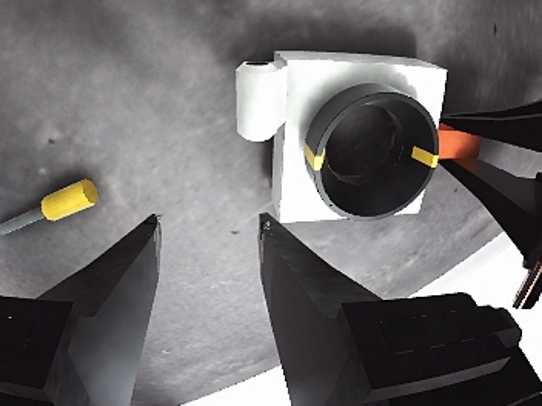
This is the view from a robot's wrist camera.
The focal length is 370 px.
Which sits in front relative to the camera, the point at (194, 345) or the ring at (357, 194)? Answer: Closer: the ring at (357, 194)
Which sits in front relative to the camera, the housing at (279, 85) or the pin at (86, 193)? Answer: Closer: the housing
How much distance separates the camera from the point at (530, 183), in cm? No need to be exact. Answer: 18 cm.
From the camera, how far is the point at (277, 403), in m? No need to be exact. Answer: It's about 0.33 m away.
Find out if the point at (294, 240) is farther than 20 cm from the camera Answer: No
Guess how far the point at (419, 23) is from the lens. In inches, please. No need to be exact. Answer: It's 7 in away.
